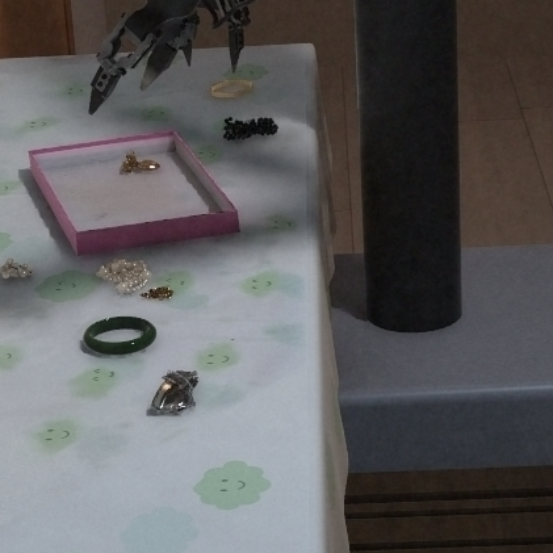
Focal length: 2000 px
1. How far away from the viewer does the white pearl necklace at <116, 267> sit? A rough figure will do.
2.2 metres.
2. i need the depth for the green jade bangle at <112, 322>
A rough figure will do.
2.1 metres.
3. Now determine: the wooden stool at <394, 514> or the silver wristwatch at <176, 401>, which is farther from the camera?
The wooden stool.
4. What's the camera's distance to the black bead necklace at <262, 122>? A rough figure will do.
2.7 metres.
5. How much distance lies between the black bead necklace at <262, 122> and the green jade bangle at <112, 322>, point to point? A rough figure will do.
0.6 metres.
